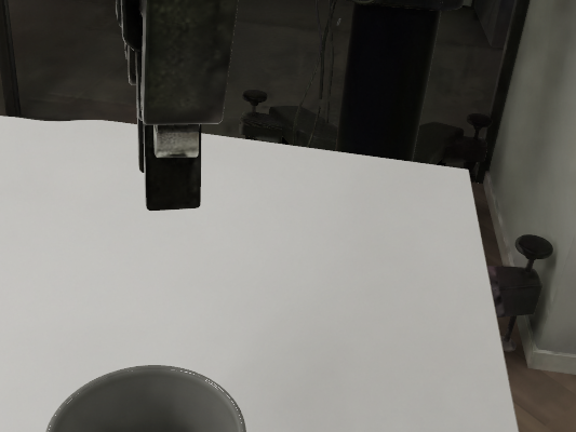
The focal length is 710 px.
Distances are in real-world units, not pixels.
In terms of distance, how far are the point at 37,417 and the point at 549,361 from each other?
141.1cm

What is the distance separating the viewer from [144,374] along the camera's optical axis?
0.338m

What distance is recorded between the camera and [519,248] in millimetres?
1569

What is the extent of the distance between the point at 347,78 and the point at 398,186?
96.7 cm

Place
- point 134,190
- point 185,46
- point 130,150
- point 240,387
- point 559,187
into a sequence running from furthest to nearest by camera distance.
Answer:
point 559,187, point 130,150, point 134,190, point 240,387, point 185,46

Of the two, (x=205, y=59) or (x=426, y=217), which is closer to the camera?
(x=205, y=59)

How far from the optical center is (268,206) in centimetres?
75.2

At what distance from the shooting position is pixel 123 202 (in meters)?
0.735

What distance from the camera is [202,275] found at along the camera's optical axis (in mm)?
632

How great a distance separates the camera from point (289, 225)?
0.722m

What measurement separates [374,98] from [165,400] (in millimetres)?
1423

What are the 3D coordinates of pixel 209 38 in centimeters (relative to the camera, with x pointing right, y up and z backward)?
(-2.4, 5.4, -21.7)

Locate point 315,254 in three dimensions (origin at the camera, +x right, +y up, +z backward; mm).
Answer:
(26, -37, -678)

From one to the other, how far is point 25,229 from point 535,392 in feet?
4.186

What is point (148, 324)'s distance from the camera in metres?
0.567

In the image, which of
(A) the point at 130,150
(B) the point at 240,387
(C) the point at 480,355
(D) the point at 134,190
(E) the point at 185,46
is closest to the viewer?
(E) the point at 185,46

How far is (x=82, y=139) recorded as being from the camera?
85.9cm

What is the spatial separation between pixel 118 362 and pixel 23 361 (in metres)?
0.068

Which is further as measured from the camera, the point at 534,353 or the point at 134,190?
the point at 534,353

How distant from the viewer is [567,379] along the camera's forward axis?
5.352 feet

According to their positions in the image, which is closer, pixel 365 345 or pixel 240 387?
pixel 240 387

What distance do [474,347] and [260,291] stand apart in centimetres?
18.6

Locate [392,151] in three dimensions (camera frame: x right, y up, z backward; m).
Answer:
(0.261, 0.160, -1.762)
